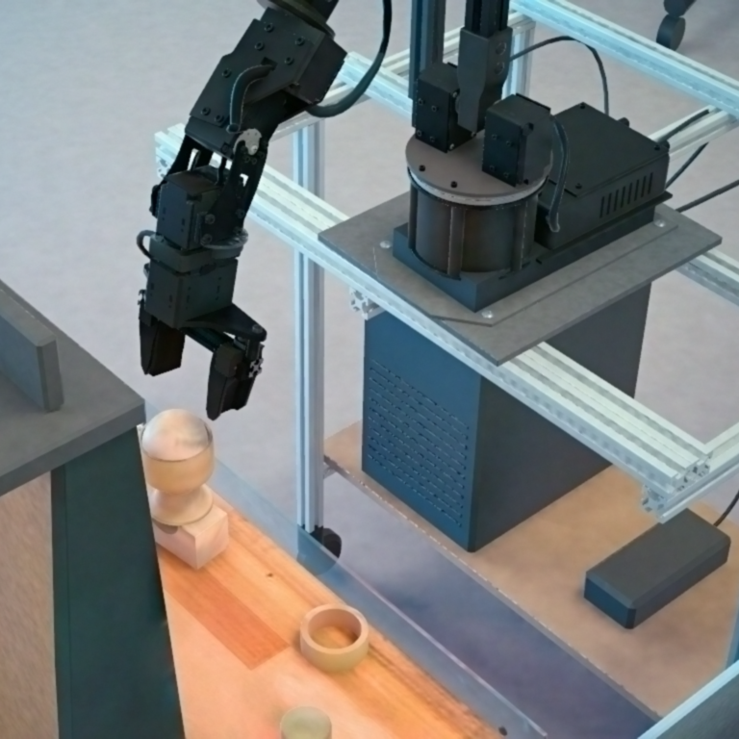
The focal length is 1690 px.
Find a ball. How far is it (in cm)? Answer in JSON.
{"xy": [161, 438], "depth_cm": 102.3}
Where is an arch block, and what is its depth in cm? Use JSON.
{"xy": [197, 537], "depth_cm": 105.3}
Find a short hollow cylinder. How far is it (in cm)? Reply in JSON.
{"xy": [326, 618], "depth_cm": 102.5}
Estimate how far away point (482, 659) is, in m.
1.72
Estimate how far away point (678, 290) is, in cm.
221.0
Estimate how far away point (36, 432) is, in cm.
61.7
